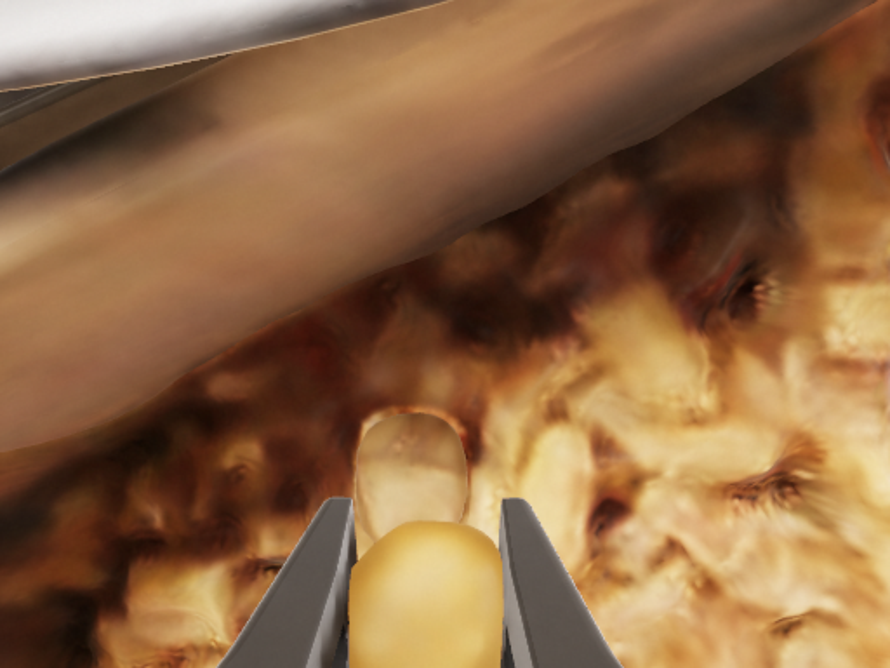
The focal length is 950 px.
> Is the arm lined up on the tan oval food chunk @ (416, 477), give or take 1 inch?
No
> How much does the wrist need to advance for the fingertips to be even with the tan oval food chunk @ (416, 477)? Tell me briefly.
2.2 inches from the fingertips.
